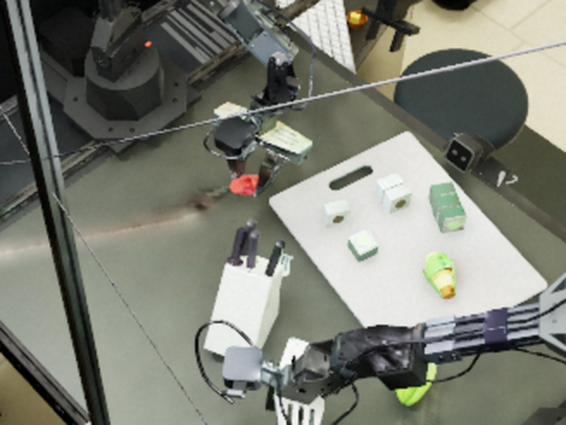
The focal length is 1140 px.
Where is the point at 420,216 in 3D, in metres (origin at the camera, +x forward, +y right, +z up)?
(1.813, 0.212, -0.007)

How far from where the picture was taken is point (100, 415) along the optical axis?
1480mm

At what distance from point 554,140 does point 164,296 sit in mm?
1502

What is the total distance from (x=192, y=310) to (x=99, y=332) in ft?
0.470

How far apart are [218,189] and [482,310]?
1.484 feet

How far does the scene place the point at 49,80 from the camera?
1.935 metres

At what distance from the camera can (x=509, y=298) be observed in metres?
1.730

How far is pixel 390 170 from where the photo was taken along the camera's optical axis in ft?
6.124

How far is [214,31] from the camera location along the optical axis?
2.054 m

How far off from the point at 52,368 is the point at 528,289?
71.3cm

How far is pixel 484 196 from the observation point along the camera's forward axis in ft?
6.070

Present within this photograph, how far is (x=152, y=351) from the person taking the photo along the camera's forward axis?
166.0 cm

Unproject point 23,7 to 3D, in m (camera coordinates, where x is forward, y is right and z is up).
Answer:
(0.894, -0.205, 0.162)

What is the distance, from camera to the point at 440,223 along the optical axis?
1.786 m

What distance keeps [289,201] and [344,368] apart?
1.764 ft

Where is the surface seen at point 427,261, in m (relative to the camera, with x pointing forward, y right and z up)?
(1.719, 0.211, -0.073)

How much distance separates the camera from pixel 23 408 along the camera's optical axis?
2426 millimetres
